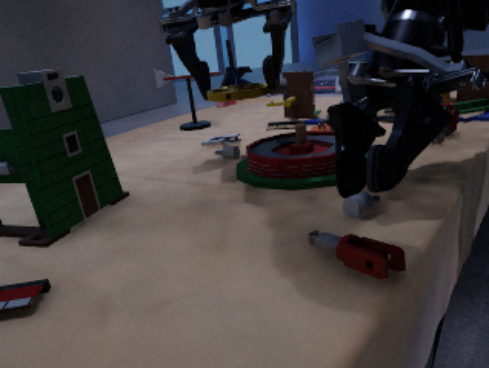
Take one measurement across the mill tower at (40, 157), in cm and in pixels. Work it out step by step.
Actual size ≈ 13.9 cm
Edges: (19, 86), (64, 236)
Size in the image = sqrt((64 - 19)^2 + (236 - 86)^2) = 157 px
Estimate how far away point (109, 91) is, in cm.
109.2
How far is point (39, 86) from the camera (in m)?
0.370
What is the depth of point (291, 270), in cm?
30.2
